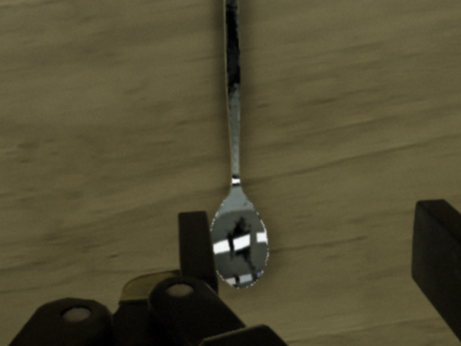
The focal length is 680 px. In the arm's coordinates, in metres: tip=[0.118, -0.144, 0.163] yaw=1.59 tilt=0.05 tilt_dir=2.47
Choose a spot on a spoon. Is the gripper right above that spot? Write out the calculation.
Spoon: pixel (239, 229)
Where the gripper would land: (249, 144)
Gap right in the image ~ -0.006 m
Gap up in the image ~ -0.034 m
Image right, in the arm's axes = (cos(yaw), sin(yaw)) = (cos(1.59), sin(1.59)) = (-0.019, 1.000)
Image up, in the arm's axes = (-sin(yaw), cos(yaw)) = (-1.000, -0.019)
Move = gap right * image right + gap up * image up = -0.006 * (-0.019, 1.000) + (-0.034) * (-1.000, -0.019) = (0.034, -0.005) m
Target = tip + move = (0.118, -0.144) + (0.034, -0.005) = (0.152, -0.149) m
Distance to move = sqrt(0.034**2 + (-0.005)**2) = 0.034 m
Lined up (within 0.02 m)? 0.034 >= 0.02, so no
